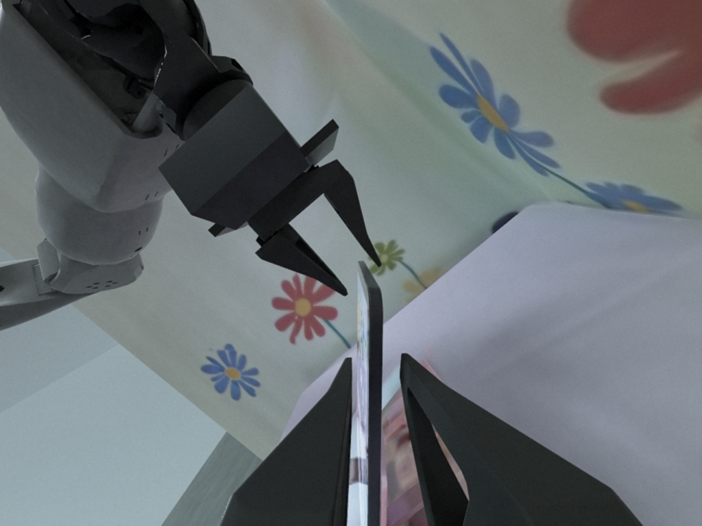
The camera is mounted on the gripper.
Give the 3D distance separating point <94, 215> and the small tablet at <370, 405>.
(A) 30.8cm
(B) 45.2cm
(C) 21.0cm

A

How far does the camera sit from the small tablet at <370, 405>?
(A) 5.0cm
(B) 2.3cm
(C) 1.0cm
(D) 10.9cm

D

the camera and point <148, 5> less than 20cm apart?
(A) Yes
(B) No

A

